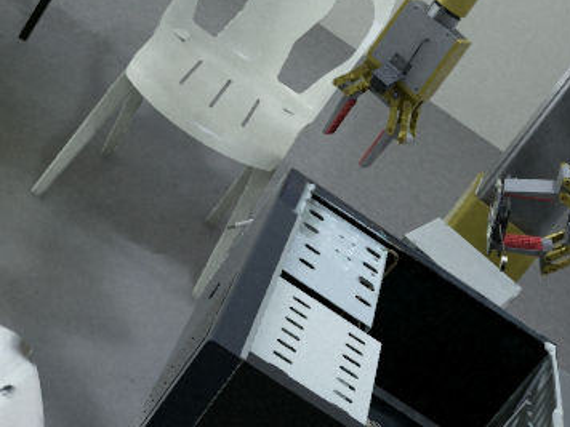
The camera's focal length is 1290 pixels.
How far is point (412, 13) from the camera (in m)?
1.590
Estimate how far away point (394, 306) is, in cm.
141.2
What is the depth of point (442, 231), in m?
1.742
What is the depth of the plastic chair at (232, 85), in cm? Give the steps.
Physical size ≈ 39.0 cm
Edge pixels: (153, 32), (302, 132)
Size in the image = √((302 - 153)² + (132 - 32)²) = 179 px
Depth = focal length × physical size / size in the image = 1290 × 39.0 / 179 = 281.1 cm
